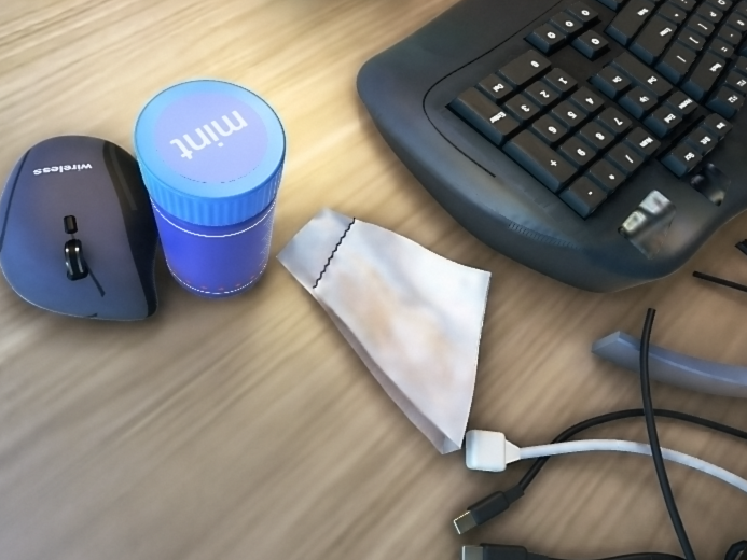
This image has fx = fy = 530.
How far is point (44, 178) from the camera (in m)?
0.239
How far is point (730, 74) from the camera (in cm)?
33.6
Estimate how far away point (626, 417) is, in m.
0.281
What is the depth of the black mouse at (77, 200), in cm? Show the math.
True size ≈ 8.9 cm
Opposite edges: (76, 316), (79, 135)
Size in pixels = √((79 - 76)² + (316 - 135)²) = 181 px
Depth = focal length × true size / size in pixels = 530 × 8.9 / 181 = 26.1 cm
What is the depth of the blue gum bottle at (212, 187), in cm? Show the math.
True size ≈ 5.3 cm
Opposite edges: (152, 205), (283, 168)
Size in pixels = √((283 - 152)² + (205 - 168)²) = 136 px
Depth = focal length × true size / size in pixels = 530 × 5.3 / 136 = 20.7 cm
